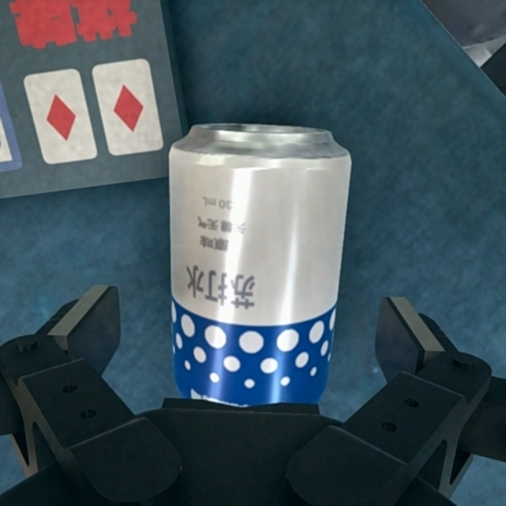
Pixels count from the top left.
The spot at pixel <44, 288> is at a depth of 223 mm.
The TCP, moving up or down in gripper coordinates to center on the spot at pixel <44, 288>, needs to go 17 mm down.
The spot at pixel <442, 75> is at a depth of 188 mm.
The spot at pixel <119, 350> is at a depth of 232 mm.
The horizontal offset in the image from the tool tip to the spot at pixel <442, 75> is 77 mm to the right.
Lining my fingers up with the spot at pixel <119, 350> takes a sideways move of 67 mm to the left.
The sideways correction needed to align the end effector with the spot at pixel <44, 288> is 100 mm to the left.
